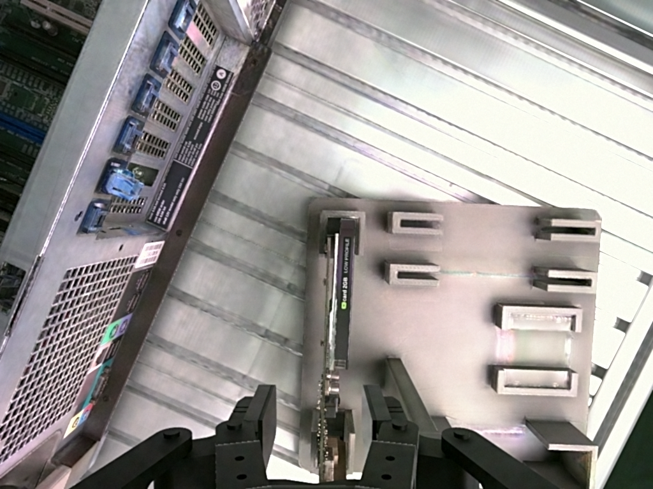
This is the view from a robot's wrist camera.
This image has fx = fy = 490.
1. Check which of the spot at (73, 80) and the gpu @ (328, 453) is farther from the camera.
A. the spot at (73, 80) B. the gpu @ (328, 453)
B
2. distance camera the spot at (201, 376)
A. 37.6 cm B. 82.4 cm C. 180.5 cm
A
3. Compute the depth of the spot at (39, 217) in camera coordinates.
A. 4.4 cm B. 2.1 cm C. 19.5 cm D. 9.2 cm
C
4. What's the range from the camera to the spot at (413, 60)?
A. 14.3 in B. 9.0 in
A
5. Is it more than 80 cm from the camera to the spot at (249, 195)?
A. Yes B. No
B
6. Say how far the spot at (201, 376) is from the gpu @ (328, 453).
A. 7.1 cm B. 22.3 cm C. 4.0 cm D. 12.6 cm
D
